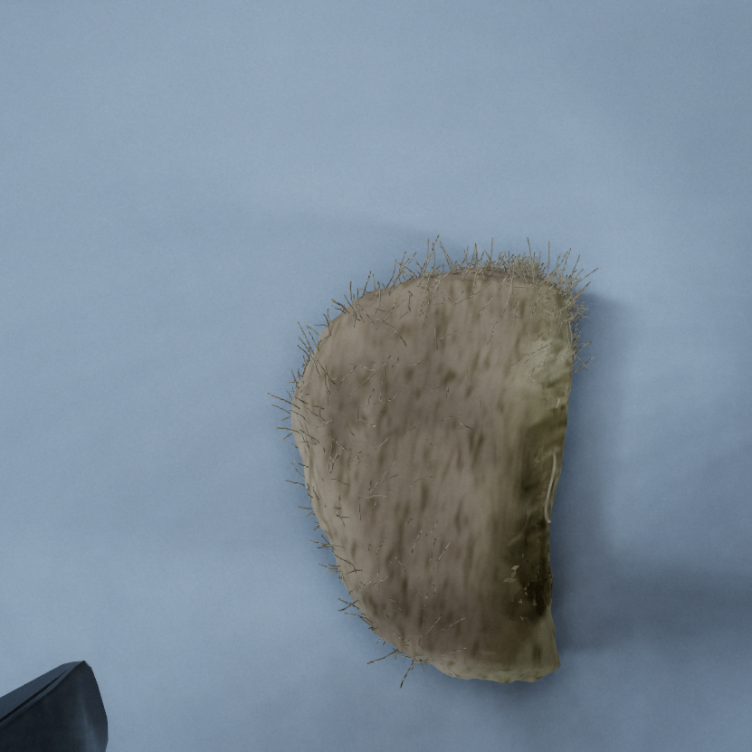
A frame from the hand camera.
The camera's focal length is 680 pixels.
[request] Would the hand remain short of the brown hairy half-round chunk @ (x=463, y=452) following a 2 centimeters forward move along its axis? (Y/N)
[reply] Y.
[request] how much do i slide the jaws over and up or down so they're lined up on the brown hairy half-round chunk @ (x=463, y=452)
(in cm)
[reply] 0.5 centimeters right, 1.3 centimeters up.
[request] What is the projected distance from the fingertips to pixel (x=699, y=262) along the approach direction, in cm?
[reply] 10.7 centimeters.
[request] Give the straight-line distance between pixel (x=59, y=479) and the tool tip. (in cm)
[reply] 12.1 centimeters.
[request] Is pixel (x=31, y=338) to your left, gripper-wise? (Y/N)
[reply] Y.
